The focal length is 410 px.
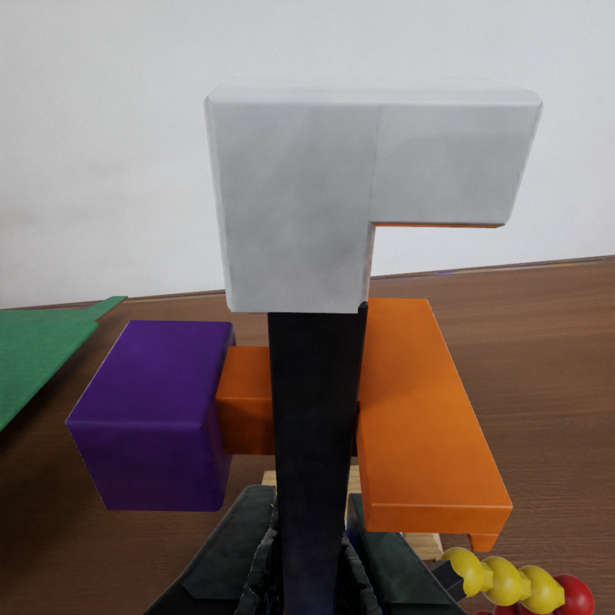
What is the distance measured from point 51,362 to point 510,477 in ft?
1.172

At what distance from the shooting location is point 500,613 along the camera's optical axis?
14.4 centimetres

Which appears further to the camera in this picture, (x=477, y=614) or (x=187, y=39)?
(x=187, y=39)

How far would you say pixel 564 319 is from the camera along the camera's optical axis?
41.8 cm

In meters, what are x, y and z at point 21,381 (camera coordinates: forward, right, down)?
(0.316, -0.219, 0.057)

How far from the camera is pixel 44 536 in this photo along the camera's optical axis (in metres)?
0.287

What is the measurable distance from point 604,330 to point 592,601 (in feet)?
1.116

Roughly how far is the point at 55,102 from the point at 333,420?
20.16 inches

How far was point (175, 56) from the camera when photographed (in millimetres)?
401

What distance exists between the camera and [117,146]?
1.472 feet

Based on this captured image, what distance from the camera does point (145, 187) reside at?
1.551ft

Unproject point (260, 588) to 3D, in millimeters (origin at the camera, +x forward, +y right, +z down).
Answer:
(50, -6, 34)

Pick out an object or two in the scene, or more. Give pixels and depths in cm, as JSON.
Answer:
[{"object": "multicoloured stand", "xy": [280, 191], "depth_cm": 3.3}]

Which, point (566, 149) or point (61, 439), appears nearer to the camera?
point (61, 439)

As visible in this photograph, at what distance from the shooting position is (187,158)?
17.87 inches

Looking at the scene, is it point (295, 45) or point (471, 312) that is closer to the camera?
point (295, 45)

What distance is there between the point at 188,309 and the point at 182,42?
285 millimetres

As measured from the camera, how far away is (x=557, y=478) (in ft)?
0.918
